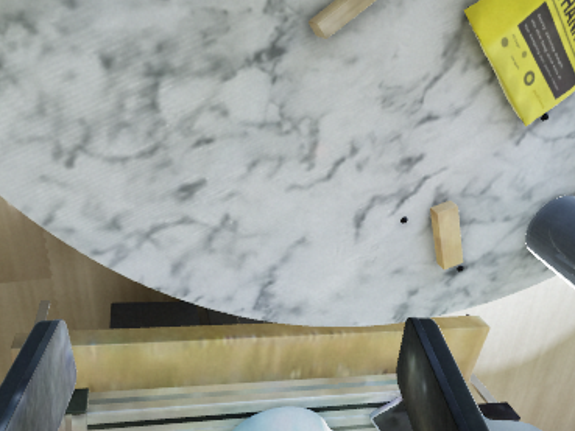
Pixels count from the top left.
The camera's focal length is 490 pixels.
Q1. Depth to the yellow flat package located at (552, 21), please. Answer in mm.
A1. 452 mm

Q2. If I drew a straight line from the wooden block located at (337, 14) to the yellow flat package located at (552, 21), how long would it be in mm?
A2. 206 mm

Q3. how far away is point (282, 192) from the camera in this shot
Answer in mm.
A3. 473 mm

